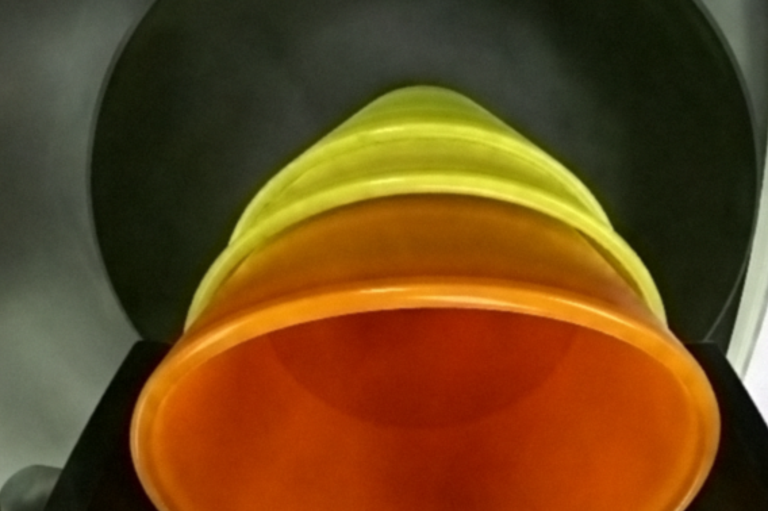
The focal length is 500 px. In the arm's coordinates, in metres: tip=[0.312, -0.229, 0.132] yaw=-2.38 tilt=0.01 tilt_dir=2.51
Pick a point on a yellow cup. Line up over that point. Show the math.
Yellow cup: at (449, 116)
Where the gripper would land: (424, 234)
Error right in the picture ≈ 0.003 m
Error up in the picture ≈ 0.040 m
Picture right, in the arm's axes = (cos(yaw), sin(yaw)) = (cos(-2.38), sin(-2.38)) = (-0.724, -0.690)
Picture up, in the arm's axes = (-sin(yaw), cos(yaw)) = (0.690, -0.724)
Move = error right · picture right + error up · picture up = 0.003 · (-0.724, -0.690) + 0.040 · (0.690, -0.724) = (0.025, -0.031) m
Goal = tip + move = (0.312, -0.229) + (0.025, -0.031) = (0.337, -0.260) m
Length of the move = √(0.025² + (-0.031)²) = 0.040 m
Lined up before the move (within 0.02 m)? 0.040 ≥ 0.02, so no
